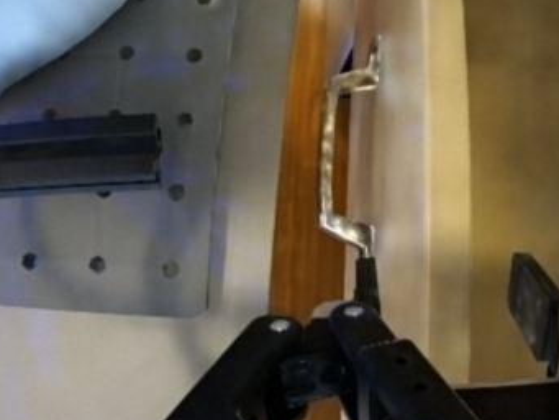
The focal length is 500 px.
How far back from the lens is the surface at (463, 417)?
7.3 cm
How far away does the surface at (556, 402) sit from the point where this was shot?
8.1 cm
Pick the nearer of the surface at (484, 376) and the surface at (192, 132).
the surface at (192, 132)
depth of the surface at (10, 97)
16.7 cm
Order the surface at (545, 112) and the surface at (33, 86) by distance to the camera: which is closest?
the surface at (33, 86)
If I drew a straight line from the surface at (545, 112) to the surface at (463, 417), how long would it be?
27.4 cm
